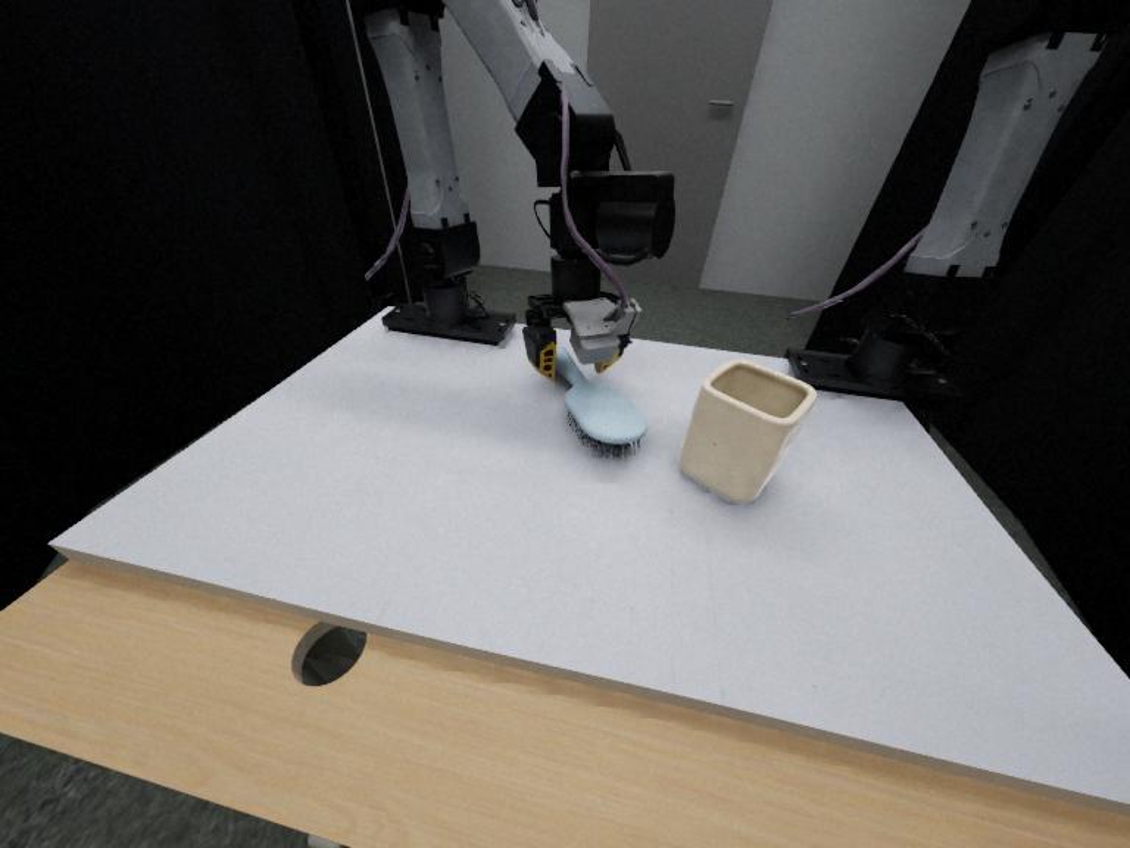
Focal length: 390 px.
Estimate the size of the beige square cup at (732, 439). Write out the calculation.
Real size ≈ 12.5 cm
Edge pixels: (707, 487), (770, 369)
Size in pixels = sqrt((770 - 707)^2 + (487 - 369)^2) = 134 px
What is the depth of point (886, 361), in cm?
49.4
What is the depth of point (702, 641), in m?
0.274
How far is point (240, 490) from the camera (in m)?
0.358
